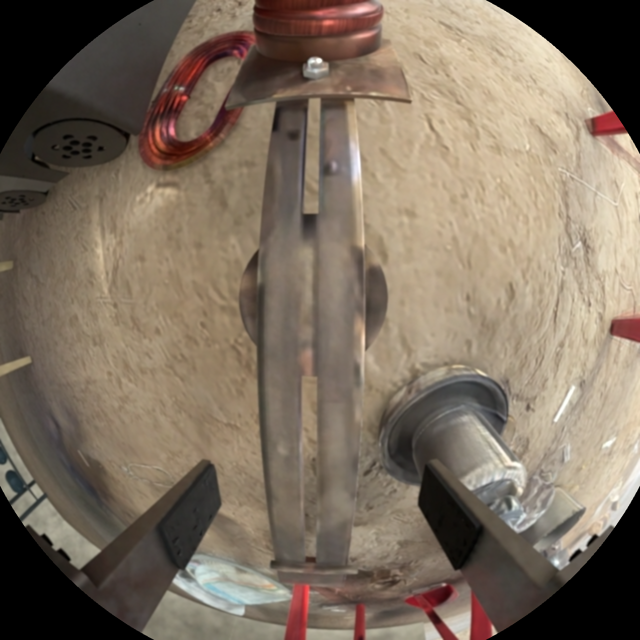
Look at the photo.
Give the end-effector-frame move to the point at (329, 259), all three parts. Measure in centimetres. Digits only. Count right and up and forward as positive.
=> [0.7, 11.4, 6.8]
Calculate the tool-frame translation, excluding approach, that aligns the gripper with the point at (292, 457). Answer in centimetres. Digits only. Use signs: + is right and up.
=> [-1.9, -2.4]
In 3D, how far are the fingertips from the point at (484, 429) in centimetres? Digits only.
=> 24.8
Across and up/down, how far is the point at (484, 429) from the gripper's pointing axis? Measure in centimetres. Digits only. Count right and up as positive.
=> [19.5, -5.2]
